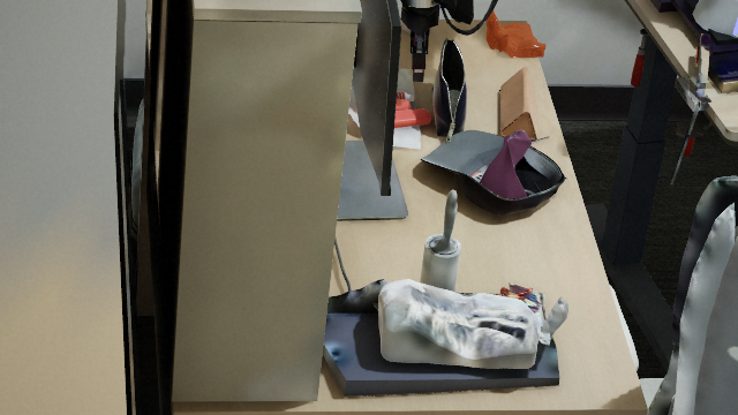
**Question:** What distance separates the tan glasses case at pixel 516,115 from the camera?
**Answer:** 445 centimetres.

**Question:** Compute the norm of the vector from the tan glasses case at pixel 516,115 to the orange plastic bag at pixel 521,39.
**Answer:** 32 centimetres.

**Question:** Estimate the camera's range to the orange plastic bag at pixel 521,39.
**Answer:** 473 centimetres.

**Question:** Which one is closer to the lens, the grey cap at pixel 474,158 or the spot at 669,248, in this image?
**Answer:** The grey cap at pixel 474,158.

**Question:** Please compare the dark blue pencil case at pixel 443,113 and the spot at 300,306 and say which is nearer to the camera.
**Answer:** The spot at 300,306.

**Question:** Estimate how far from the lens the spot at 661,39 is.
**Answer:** 481 centimetres.

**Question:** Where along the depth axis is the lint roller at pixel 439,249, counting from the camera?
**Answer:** 398 centimetres.

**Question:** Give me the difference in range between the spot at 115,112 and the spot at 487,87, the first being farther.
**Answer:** 115 centimetres.

